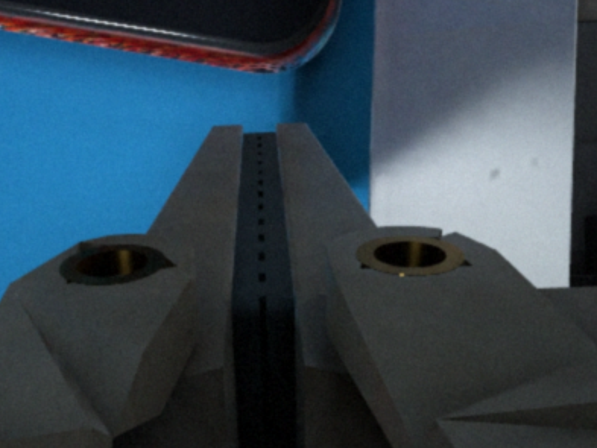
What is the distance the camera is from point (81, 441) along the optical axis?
0.03 metres

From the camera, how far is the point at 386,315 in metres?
0.04

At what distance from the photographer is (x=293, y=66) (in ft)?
0.39

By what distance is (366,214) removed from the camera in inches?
2.57

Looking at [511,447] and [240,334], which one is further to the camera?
[240,334]

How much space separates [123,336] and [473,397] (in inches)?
0.61

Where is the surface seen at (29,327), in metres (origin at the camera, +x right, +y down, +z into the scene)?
(-0.013, 0.005, 0.034)

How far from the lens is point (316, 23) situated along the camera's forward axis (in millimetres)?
116

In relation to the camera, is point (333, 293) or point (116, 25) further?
point (116, 25)

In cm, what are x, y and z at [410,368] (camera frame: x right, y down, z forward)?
(0.5, 0.6, 3.3)

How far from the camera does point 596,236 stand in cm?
70.1

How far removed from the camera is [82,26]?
4.56 inches

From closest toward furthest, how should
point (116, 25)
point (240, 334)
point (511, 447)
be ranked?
1. point (511, 447)
2. point (240, 334)
3. point (116, 25)

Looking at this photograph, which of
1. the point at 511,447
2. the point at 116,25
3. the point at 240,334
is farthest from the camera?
the point at 116,25

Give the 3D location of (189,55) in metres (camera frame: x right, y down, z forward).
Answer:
(-0.017, -0.026, 0.118)

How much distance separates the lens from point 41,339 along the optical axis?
3.3 centimetres

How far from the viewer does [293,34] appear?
0.378ft

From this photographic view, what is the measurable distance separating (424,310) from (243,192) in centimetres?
4.2

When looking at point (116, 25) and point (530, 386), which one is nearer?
point (530, 386)

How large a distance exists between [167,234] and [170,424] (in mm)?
24

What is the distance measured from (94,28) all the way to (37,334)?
3.62 inches

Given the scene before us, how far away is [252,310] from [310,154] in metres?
0.04
